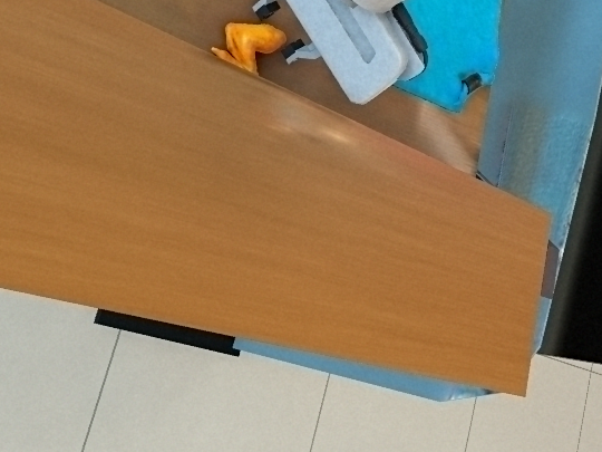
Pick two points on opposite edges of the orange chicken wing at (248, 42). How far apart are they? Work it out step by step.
True span ≈ 4.7 cm
Edge pixels: (225, 31), (269, 53)
Span in the image = √((269 − 225)² + (53 − 31)²) = 49 px
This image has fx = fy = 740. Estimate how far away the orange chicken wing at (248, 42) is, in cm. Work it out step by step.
Distance = focal length × true span / span in the image = 740 × 4.7 / 49 = 71.0 cm
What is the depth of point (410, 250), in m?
0.680
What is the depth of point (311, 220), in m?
0.610
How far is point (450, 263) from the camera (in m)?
0.713
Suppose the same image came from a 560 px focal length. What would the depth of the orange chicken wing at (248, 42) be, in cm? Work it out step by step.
Distance = focal length × true span / span in the image = 560 × 4.7 / 49 = 53.7 cm
